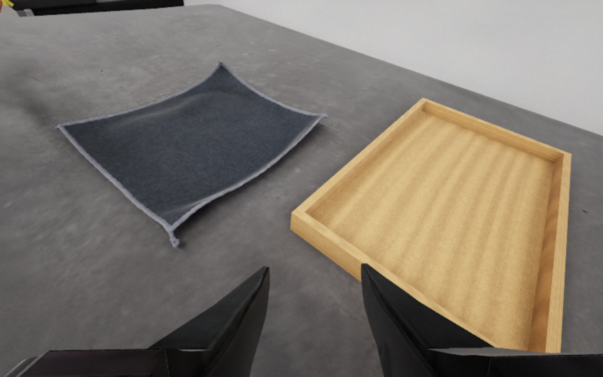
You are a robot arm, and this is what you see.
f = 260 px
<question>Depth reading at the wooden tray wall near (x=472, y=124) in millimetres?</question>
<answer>roughly 379 mm</answer>
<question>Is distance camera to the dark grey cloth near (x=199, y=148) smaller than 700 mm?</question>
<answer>yep</answer>
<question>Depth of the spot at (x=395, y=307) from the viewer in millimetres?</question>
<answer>roughly 81 mm</answer>
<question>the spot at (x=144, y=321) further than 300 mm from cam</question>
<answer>nope</answer>
